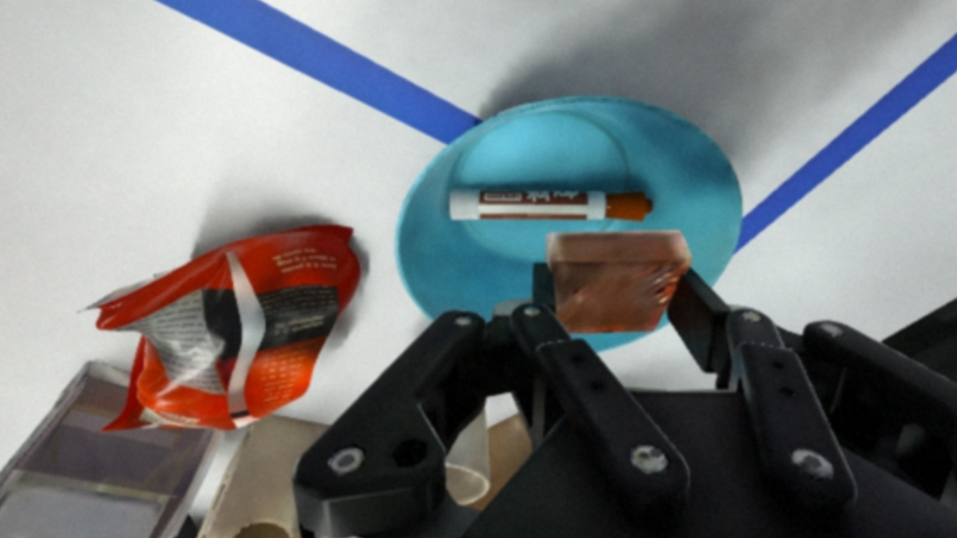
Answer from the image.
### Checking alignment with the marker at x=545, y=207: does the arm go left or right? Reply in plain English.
left

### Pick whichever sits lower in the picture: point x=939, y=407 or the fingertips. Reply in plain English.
In the picture, point x=939, y=407 appears lower than the fingertips.

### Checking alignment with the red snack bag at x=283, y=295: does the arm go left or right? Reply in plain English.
left

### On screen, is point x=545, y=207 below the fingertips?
No.

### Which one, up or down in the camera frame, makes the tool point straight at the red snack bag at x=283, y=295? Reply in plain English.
Shift down, then it points at the red snack bag at x=283, y=295.

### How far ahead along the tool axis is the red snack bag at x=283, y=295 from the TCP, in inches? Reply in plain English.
Roughly 3.3 inches ahead of the tips.

